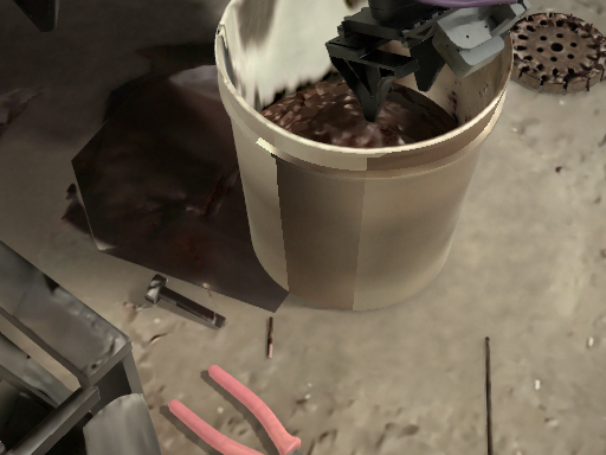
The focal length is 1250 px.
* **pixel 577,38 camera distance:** 142 cm
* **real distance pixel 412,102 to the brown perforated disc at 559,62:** 28 cm
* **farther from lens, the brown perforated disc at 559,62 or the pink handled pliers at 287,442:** The brown perforated disc
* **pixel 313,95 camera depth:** 117 cm
